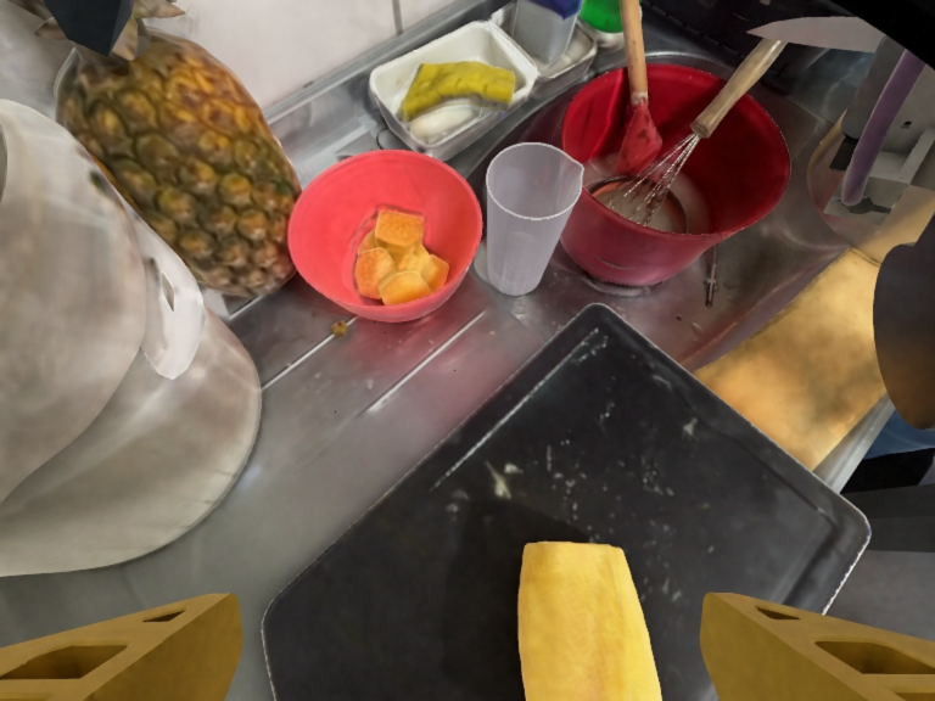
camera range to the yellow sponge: 41.5 cm.
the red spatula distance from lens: 49.2 cm.
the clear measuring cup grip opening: 8.0 cm.
